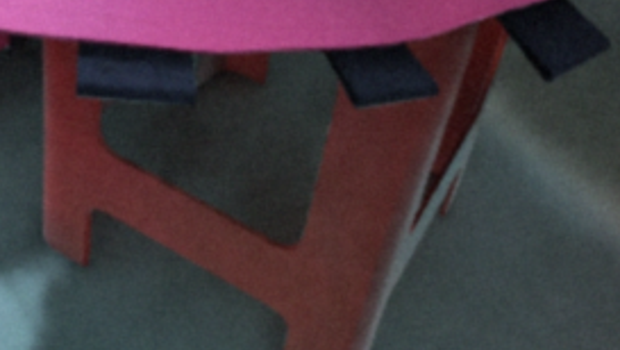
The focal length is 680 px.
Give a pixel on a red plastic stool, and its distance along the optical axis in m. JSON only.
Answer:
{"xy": [371, 192], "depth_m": 0.475}

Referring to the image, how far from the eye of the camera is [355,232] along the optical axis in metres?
0.505

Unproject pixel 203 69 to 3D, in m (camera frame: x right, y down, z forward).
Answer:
(-0.142, -0.140, 0.917)

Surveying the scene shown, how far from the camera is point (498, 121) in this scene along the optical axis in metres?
0.998

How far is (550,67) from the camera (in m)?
0.267

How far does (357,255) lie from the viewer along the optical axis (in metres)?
0.519

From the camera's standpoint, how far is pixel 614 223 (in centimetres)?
90.0

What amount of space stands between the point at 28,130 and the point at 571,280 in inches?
27.05

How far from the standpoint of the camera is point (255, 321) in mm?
717

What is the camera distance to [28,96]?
875mm

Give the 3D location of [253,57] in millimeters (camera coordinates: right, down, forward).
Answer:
(-76, -158, 934)

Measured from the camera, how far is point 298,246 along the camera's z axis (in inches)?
21.49
